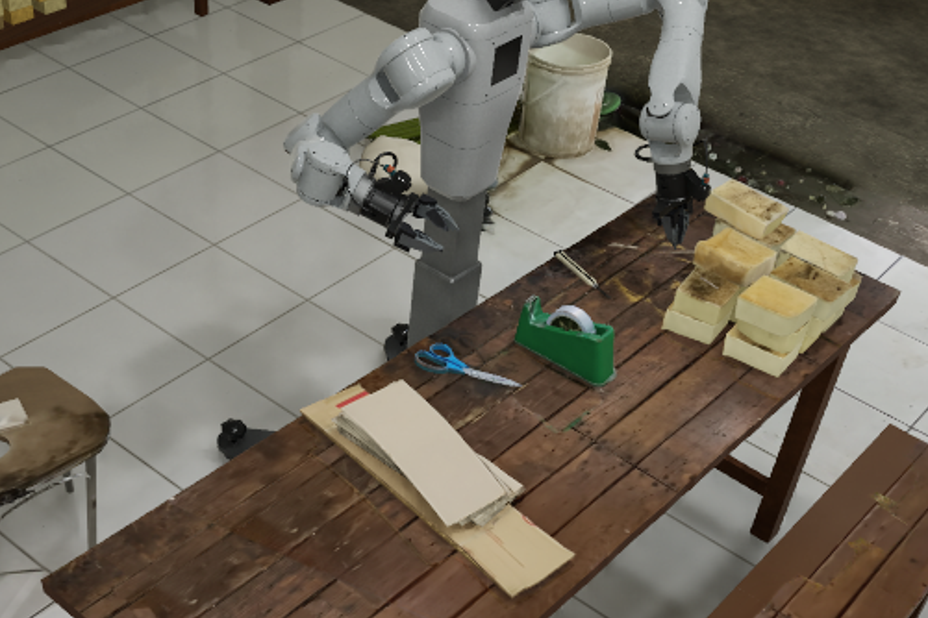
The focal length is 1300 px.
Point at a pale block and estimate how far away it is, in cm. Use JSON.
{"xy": [823, 258], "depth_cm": 265.1}
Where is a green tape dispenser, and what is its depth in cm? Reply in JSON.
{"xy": [575, 350], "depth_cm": 249.5}
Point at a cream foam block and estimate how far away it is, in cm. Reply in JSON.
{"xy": [723, 300], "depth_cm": 259.2}
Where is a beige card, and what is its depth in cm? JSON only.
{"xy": [391, 420], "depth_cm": 229.0}
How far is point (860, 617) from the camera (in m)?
2.545
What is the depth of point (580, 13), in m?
2.674
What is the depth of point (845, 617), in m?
2.541
